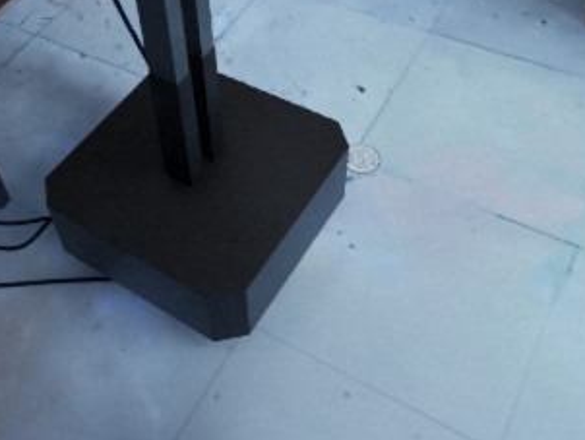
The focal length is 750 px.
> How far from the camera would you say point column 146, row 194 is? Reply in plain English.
Along the camera's viewing axis, point column 146, row 194 is 1.82 m out.
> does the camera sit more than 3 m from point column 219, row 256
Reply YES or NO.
NO
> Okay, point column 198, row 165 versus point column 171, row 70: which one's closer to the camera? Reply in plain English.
Of point column 198, row 165 and point column 171, row 70, nearest the camera position is point column 171, row 70.
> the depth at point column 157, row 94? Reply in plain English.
Point column 157, row 94 is at a depth of 1.61 m.
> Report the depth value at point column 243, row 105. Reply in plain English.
The camera is separated from point column 243, row 105 by 2.00 m.
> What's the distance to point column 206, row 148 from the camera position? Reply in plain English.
The distance from the camera to point column 206, row 148 is 1.85 m.
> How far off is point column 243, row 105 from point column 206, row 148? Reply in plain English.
Between point column 206, row 148 and point column 243, row 105, the distance is 0.21 m.
